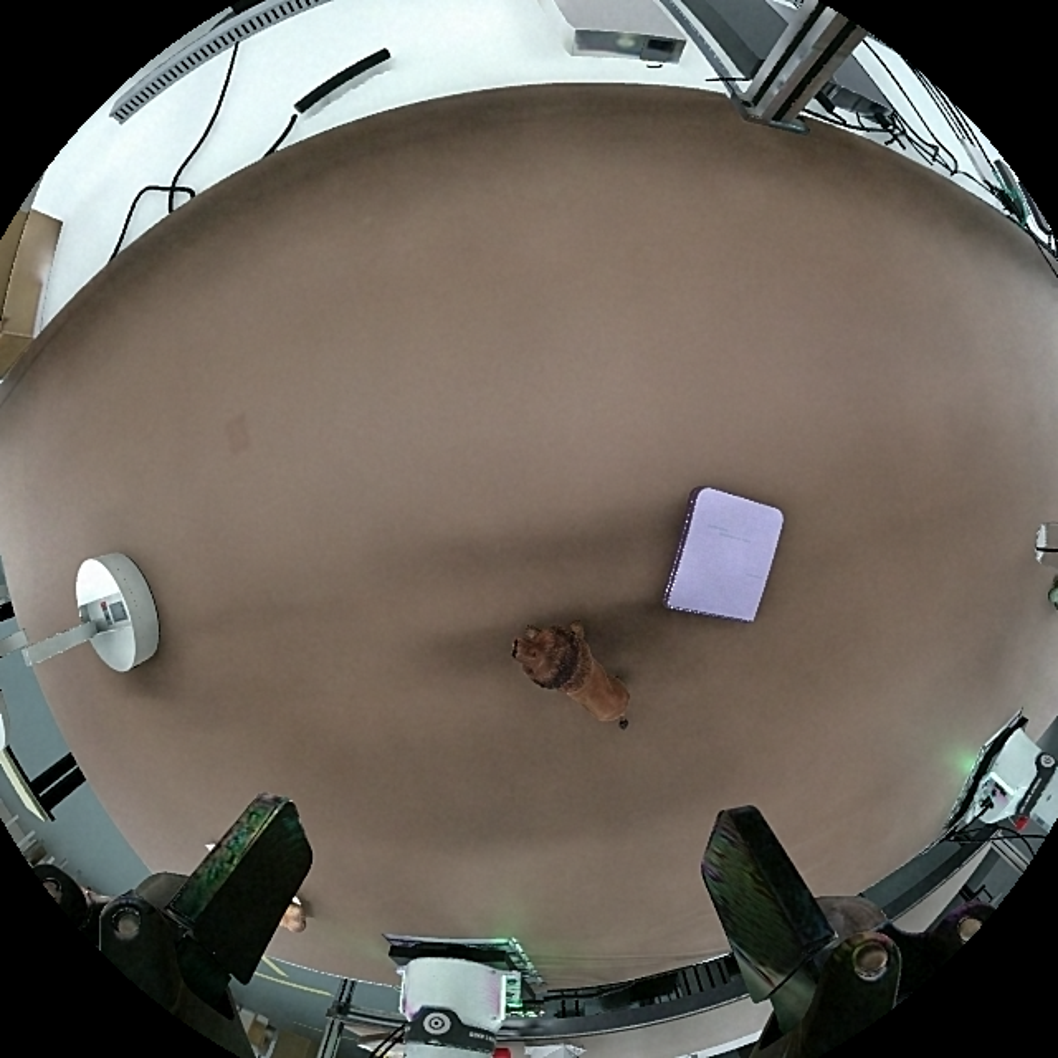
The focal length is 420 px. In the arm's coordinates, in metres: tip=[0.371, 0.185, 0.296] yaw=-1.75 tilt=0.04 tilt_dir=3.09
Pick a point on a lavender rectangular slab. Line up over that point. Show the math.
Lavender rectangular slab: pixel (721, 587)
Going straight down, the gripper lands at: (521, 578)
Offset right in the picture ≈ 0.139 m
Offset up in the picture ≈ -0.006 m
Picture right, in the arm's axes = (cos(yaw), sin(yaw)) = (cos(-1.75), sin(-1.75)) = (-0.178, -0.984)
Picture up, in the arm's axes = (-sin(yaw), cos(yaw)) = (0.984, -0.178)
Move = offset right × picture right + offset up × picture up = 0.139 × (-0.178, -0.984) + (-0.006) × (0.984, -0.178) = (-0.031, -0.136) m
New position = tip + move = (0.371, 0.185) + (-0.031, -0.136) = (0.340, 0.049) m
Length of the move = √((-0.031)² + (-0.136)²) = 0.139 m
Already lined up (within 0.02 m)? 0.139 ≥ 0.02, so no
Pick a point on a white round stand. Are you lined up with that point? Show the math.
White round stand: pixel (114, 584)
Going straight down, the gripper lands at: (521, 578)
Offset right in the picture ≈ -0.375 m
Offset up in the picture ≈ -0.010 m
Picture right, in the arm's axes = (cos(yaw), sin(yaw)) = (cos(-1.75), sin(-1.75)) = (-0.178, -0.984)
Picture up, in the arm's axes = (-sin(yaw), cos(yaw)) = (0.984, -0.178)
Move = offset right × picture right + offset up × picture up = -0.375 × (-0.178, -0.984) + (-0.010) × (0.984, -0.178) = (0.057, 0.371) m
New position = tip + move = (0.371, 0.185) + (0.057, 0.371) = (0.428, 0.556) m
Length of the move = √(0.057² + 0.371²) = 0.375 m
Lined up (within 0.02 m)? 0.375 ≥ 0.02, so no
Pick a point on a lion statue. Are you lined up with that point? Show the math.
Lion statue: pixel (574, 665)
Going straight down, the gripper lands at: (521, 578)
Offset right in the picture ≈ 0.029 m
Offset up in the picture ≈ -0.031 m
Picture right, in the arm's axes = (cos(yaw), sin(yaw)) = (cos(-1.75), sin(-1.75)) = (-0.178, -0.984)
Picture up, in the arm's axes = (-sin(yaw), cos(yaw)) = (0.984, -0.178)
Move = offset right × picture right + offset up × picture up = 0.029 × (-0.178, -0.984) + (-0.031) × (0.984, -0.178) = (-0.036, -0.023) m
New position = tip + move = (0.371, 0.185) + (-0.036, -0.023) = (0.335, 0.162) m
Length of the move = √((-0.036)² + (-0.023)²) = 0.043 m
Lined up (within 0.02 m)? 0.043 ≥ 0.02, so no
